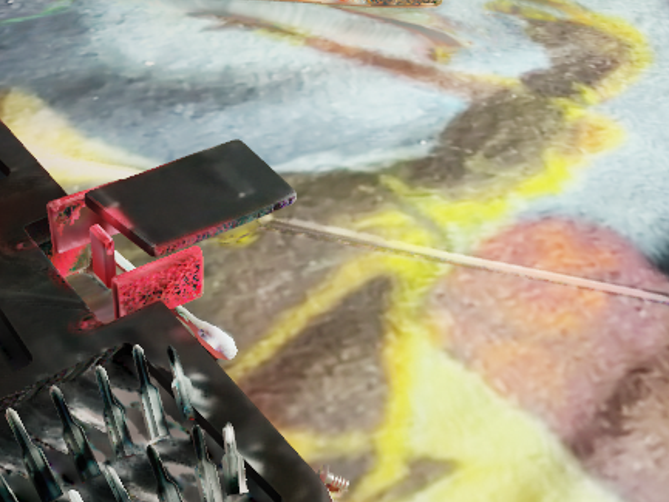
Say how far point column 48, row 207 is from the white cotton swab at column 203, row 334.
approx 43 mm
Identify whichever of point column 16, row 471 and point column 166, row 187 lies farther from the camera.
Point column 166, row 187 is the more distant one.
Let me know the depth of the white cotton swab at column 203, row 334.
257 mm from the camera.
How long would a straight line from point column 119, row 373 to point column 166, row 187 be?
Approximately 42 mm.
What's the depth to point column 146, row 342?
It's 231 mm away.
